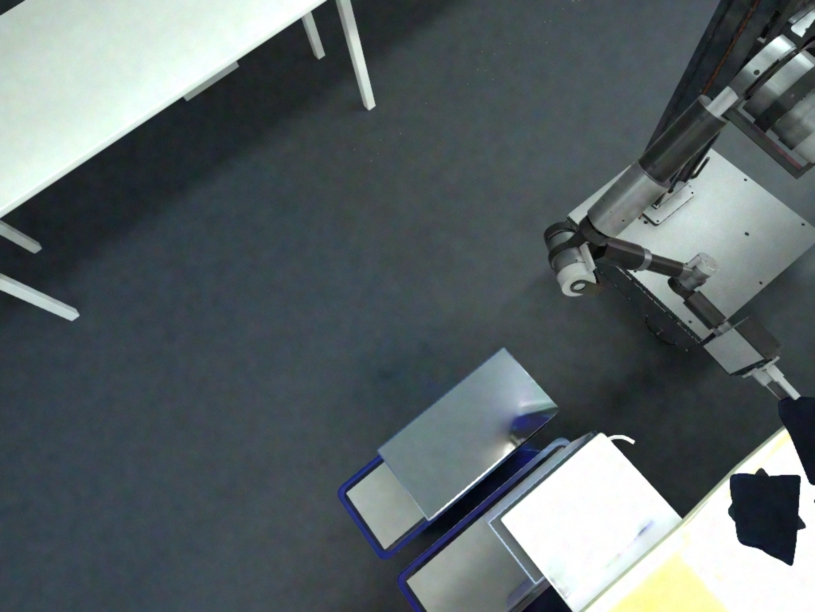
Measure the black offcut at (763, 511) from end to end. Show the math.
True size ~ 13.5 cm
Opposite edges: (762, 551), (765, 475)
Size in pixels = sqrt((765 - 762)**2 + (551 - 475)**2) = 76 px
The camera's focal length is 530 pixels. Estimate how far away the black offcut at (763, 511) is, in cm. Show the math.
Depth = focal length * true size / size in pixels = 530 * 13.5 / 76 = 94.1 cm
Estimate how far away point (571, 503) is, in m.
1.11
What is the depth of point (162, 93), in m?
1.51
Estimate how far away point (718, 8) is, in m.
1.07
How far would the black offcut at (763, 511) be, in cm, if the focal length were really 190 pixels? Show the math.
Depth = focal length * true size / size in pixels = 190 * 13.5 / 76 = 33.8 cm
